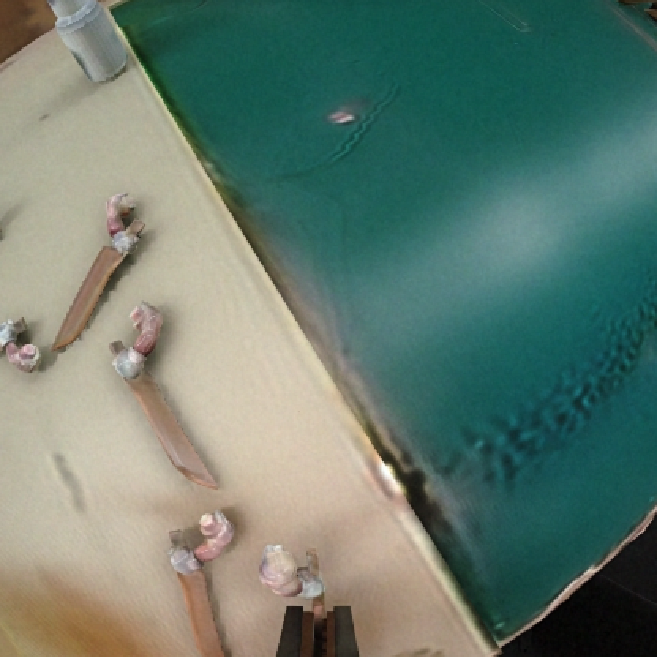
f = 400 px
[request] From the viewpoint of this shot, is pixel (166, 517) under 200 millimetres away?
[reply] yes
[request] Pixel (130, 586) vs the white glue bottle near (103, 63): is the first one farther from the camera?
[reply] no
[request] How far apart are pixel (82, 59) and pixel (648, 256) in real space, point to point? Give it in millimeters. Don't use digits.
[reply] two hundred eighty-one millimetres
